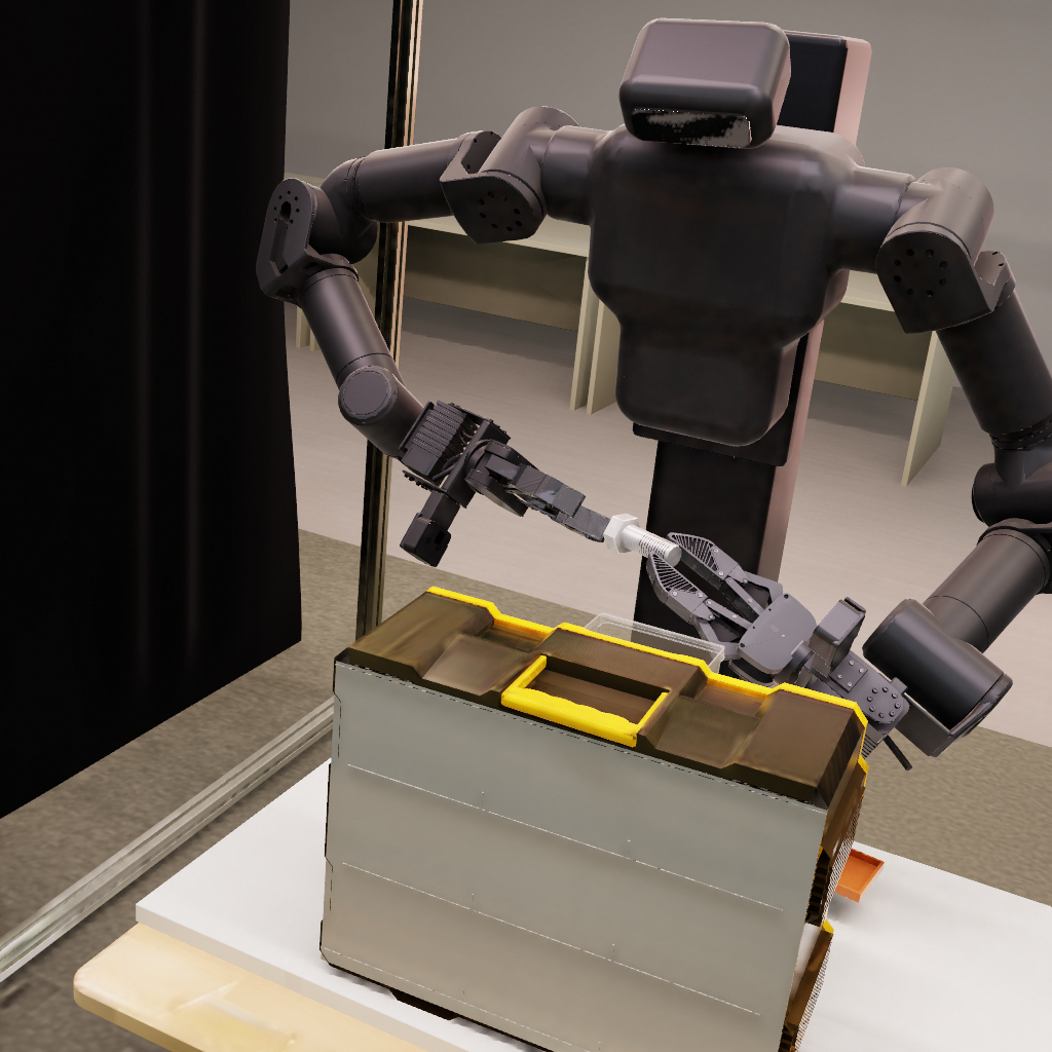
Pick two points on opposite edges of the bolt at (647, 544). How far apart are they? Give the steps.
True size ≈ 6.6 cm
Edges: (621, 532), (679, 559)
Apparent size = √((679 − 621)² + (559 − 532)²) = 64 px
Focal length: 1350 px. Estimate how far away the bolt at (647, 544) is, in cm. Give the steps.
Distance = focal length × true size / apparent size = 1350 × 6.6 / 64 = 139.2 cm
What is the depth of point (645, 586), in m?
1.708
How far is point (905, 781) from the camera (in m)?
2.820
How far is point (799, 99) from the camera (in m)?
1.465
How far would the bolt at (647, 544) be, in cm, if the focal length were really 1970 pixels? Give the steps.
Distance = focal length × true size / apparent size = 1970 × 6.6 / 64 = 203.2 cm
